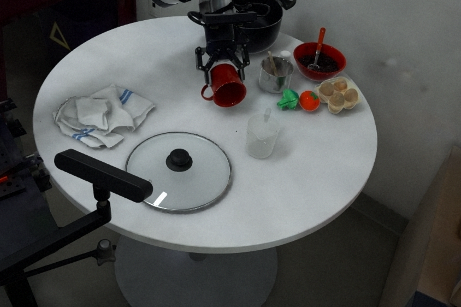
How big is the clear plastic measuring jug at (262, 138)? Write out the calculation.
Real size ≈ 11.1 cm
Edges: (261, 158), (264, 113)
Size in the image = sqrt((264 - 261)^2 + (158 - 113)^2) = 45 px
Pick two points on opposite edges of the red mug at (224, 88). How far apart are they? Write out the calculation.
Real size ≈ 11.1 cm
Edges: (218, 105), (234, 67)
Size in the image = sqrt((234 - 218)^2 + (105 - 67)^2) = 41 px
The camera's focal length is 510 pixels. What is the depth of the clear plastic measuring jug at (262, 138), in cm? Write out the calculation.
Distance = focal length * real size / size in the image = 510 * 11.1 / 45 = 125.8 cm
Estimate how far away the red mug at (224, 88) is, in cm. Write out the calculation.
Distance = focal length * real size / size in the image = 510 * 11.1 / 41 = 138.1 cm
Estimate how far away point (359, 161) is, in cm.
131.4
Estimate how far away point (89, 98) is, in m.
1.293
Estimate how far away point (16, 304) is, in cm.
149.8
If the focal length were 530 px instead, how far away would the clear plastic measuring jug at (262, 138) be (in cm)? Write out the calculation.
Distance = focal length * real size / size in the image = 530 * 11.1 / 45 = 130.7 cm
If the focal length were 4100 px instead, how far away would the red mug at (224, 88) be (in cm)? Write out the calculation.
Distance = focal length * real size / size in the image = 4100 * 11.1 / 41 = 1110.0 cm
